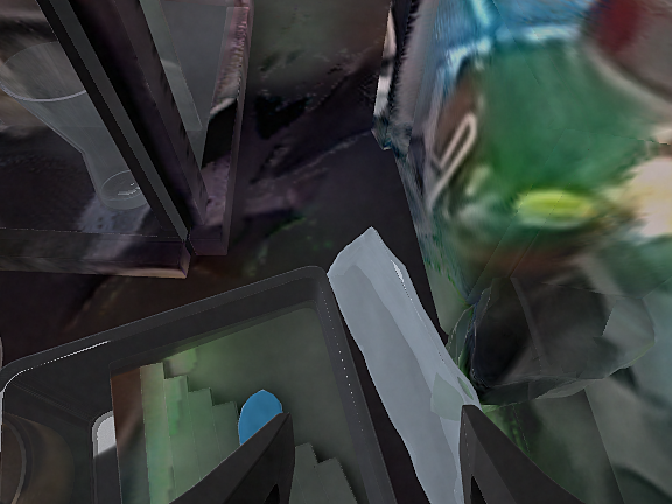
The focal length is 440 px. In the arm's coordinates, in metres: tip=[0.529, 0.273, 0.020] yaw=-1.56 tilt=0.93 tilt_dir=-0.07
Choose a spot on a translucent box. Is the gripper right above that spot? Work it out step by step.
Translucent box: at (42, 419)
Spot straight below the gripper: (359, 471)
Gap right in the picture: about -0.129 m
Gap up in the picture: about 0.018 m
Picture right, in the arm's axes = (cos(yaw), sin(yaw)) = (cos(-1.56), sin(-1.56)) = (0.011, -1.000)
Picture up, in the arm's axes = (-sin(yaw), cos(yaw)) = (1.000, 0.011)
Move = gap right * picture right + gap up * picture up = -0.129 * (0.011, -1.000) + 0.018 * (1.000, 0.011) = (0.017, 0.129) m
Goal = tip + move = (0.529, 0.273) + (0.017, 0.129) = (0.546, 0.402) m
Distance to move = sqrt(0.017^2 + 0.129^2) = 0.130 m
Lined up (within 0.02 m)? 0.130 >= 0.02, so no
